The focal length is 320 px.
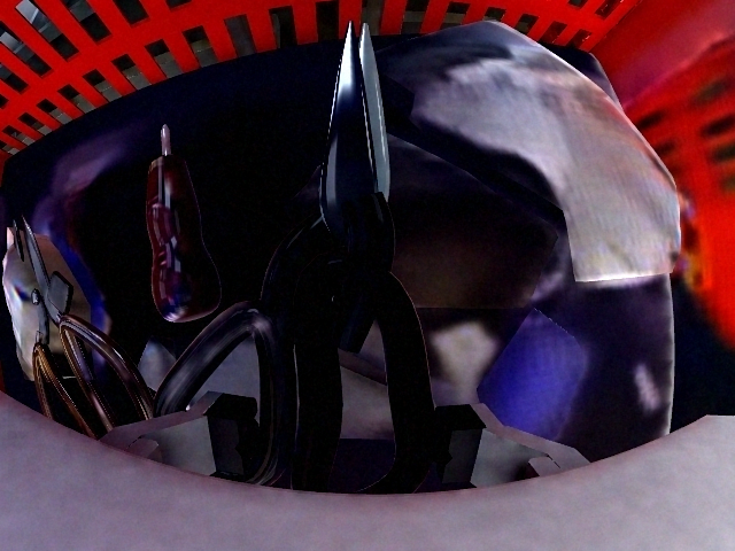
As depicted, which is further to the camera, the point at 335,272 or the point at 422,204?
the point at 422,204

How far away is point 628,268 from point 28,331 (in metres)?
0.38

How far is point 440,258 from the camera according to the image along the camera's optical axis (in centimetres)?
15.4

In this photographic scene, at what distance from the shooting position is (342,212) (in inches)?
3.23

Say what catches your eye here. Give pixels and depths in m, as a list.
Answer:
- red handled awl (173,280): 0.102 m
- bronze handled scissors (56,304): 0.121 m

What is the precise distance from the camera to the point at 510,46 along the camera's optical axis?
0.13 metres

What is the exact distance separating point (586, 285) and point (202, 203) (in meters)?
0.23

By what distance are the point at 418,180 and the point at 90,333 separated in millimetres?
189

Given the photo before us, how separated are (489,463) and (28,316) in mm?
244

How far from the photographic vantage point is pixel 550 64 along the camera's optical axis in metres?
0.13

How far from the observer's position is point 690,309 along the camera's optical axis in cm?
14.6

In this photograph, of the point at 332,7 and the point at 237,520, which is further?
the point at 332,7

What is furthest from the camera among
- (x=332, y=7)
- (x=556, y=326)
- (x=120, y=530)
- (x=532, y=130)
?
(x=332, y=7)

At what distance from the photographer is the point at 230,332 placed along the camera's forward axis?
0.254 ft

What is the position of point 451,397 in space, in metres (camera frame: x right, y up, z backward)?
(0.048, -0.069, -0.167)

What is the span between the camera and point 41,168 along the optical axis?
0.15 metres

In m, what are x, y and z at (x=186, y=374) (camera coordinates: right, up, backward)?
(-0.050, -0.027, -0.076)

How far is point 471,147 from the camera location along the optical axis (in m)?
0.14
